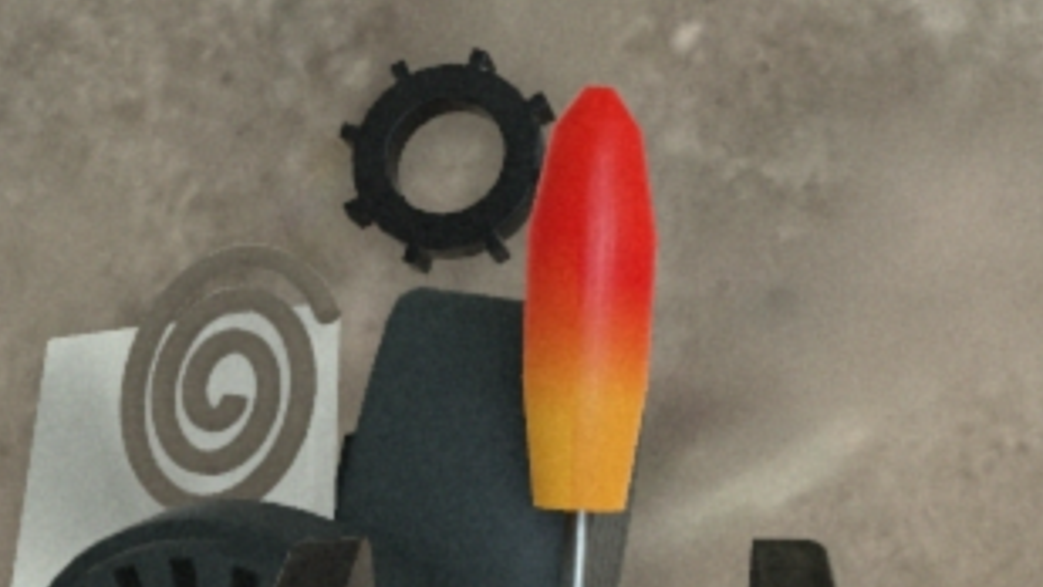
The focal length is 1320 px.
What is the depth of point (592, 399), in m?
0.23
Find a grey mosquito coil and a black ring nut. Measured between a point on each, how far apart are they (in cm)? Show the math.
Grey mosquito coil: pixel (285, 261), depth ≈ 27.7 cm
Black ring nut: pixel (494, 231), depth ≈ 30.2 cm
Offset in the image plane ≈ 4.3 cm
Depth offset = 30.2 - 27.7 = 2.5 cm
Total distance = √(offset in the image plane² + depth offset²) = √(4.3² + 2.5²) = 5.0 cm
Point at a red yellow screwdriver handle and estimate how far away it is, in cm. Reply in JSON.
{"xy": [568, 406], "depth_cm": 23.3}
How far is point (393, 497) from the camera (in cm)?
24.8
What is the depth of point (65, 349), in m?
0.31
